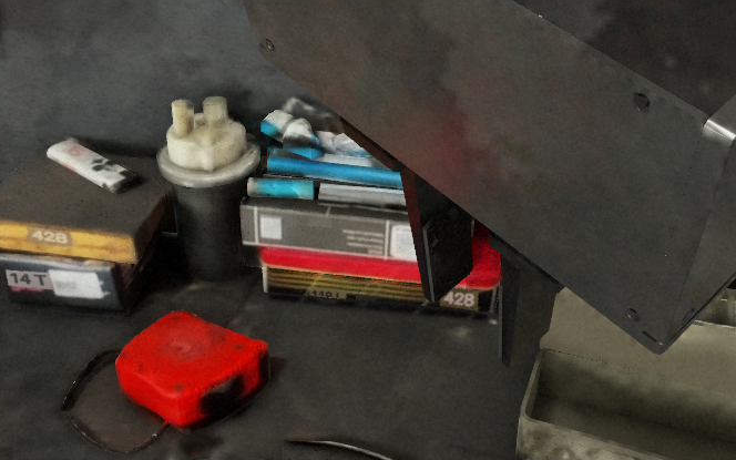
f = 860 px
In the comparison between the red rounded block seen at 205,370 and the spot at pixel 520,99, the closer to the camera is the spot at pixel 520,99.
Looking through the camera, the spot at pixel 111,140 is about 63.3 centimeters away.
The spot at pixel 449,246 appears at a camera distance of 32.5 centimeters.
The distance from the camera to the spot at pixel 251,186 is 57.3 centimeters.
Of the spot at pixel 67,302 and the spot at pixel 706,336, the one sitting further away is the spot at pixel 67,302.
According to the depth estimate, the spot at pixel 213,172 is 56.7 centimeters from the camera.
